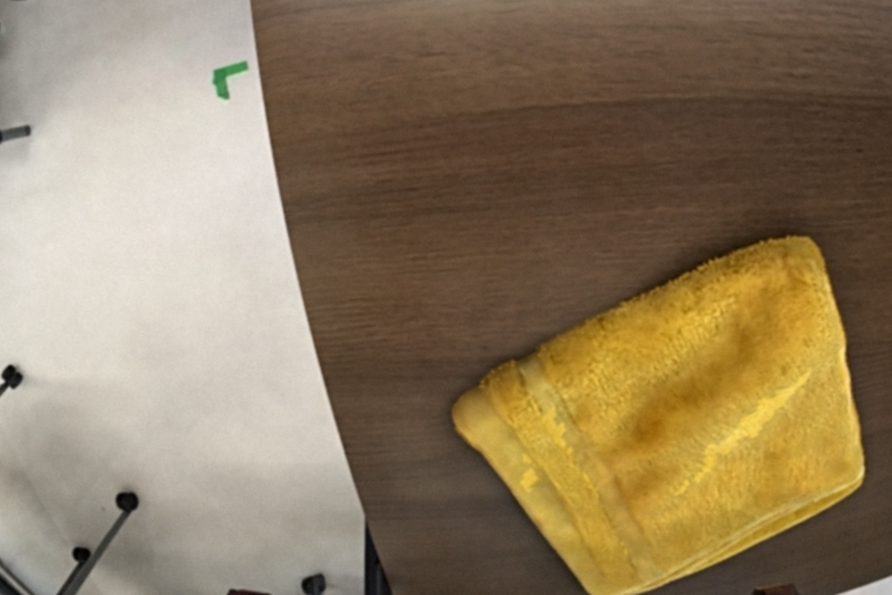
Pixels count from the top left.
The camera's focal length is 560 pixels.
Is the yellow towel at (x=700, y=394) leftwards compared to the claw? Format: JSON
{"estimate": false}

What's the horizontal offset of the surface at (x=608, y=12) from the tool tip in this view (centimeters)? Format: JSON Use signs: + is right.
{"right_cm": 3.9}

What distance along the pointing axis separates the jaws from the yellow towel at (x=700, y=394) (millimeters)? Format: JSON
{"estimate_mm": 117}

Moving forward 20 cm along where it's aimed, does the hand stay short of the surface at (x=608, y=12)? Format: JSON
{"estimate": false}

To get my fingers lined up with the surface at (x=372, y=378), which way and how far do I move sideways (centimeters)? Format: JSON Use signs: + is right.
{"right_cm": -6.0}

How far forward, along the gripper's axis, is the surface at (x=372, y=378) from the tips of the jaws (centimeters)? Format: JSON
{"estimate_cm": 14.3}

